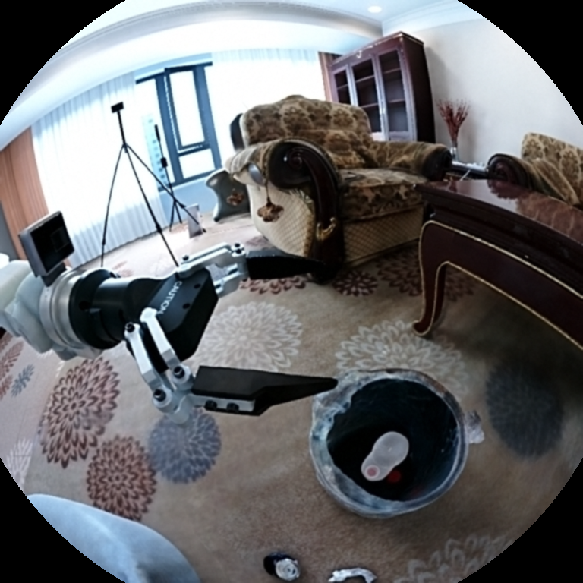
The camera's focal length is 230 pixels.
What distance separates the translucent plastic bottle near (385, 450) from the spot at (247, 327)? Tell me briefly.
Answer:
Close to 727 mm.
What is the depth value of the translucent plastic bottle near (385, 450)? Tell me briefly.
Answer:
265 mm or so.
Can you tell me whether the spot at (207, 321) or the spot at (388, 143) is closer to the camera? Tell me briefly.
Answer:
Closer: the spot at (207, 321)
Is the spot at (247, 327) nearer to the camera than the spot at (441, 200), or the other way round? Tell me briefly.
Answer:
It's the spot at (441, 200).
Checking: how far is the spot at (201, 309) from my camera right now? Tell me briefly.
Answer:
Looks like 139 mm.
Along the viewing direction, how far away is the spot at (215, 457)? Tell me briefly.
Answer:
484 mm, roughly.
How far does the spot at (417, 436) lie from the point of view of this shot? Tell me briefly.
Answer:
383 mm.
